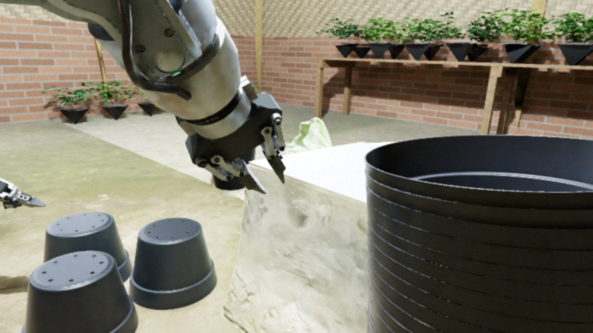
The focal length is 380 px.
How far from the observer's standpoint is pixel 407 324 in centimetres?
28.3

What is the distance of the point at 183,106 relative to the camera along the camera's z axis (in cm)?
26.4

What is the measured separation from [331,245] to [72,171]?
1.713 meters

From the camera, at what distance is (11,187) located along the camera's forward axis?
2.813 feet

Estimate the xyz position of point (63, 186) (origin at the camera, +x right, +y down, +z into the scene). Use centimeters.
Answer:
(-103.5, 8.8, 168.8)

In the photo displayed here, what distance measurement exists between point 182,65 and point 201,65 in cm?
3.4

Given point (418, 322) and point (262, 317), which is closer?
point (418, 322)

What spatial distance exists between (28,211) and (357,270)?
4.438 ft

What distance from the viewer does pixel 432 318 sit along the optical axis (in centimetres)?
26.3

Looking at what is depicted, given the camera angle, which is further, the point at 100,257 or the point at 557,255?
the point at 100,257

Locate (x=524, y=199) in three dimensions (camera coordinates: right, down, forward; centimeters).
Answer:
(12.9, 1.9, 21.5)

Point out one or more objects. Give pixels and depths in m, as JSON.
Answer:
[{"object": "black plastic pot", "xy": [162, 276], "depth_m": 0.897}]

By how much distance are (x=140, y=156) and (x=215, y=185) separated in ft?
2.403

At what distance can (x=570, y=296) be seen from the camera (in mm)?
220

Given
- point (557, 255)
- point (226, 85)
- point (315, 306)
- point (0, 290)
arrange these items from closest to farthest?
point (557, 255), point (226, 85), point (315, 306), point (0, 290)

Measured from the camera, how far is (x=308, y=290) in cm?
70.9

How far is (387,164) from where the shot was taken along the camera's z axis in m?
0.391

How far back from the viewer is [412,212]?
0.850 ft
